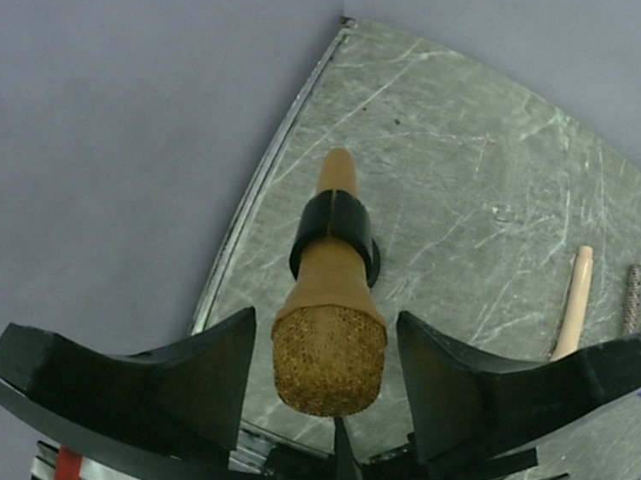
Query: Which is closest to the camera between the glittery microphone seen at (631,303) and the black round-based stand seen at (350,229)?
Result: I'd say the black round-based stand.
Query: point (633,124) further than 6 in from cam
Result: Yes
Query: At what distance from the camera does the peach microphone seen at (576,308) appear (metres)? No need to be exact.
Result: Looks like 0.34 m.
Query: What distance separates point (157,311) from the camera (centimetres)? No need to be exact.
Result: Roughly 35 cm from the viewpoint.
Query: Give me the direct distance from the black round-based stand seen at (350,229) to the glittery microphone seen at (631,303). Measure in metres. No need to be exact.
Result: Close to 0.59 m.
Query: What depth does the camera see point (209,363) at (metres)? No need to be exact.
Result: It's 0.09 m away.
